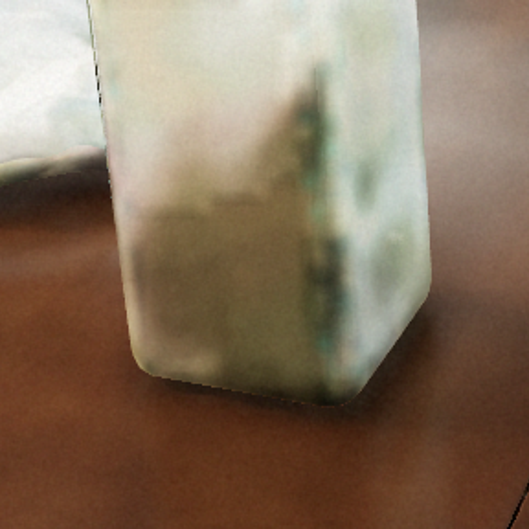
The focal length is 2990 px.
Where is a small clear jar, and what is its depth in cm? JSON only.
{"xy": [307, 133], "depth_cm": 46.3}
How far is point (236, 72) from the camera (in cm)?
46.3
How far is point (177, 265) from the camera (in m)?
0.488
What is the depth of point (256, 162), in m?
0.470
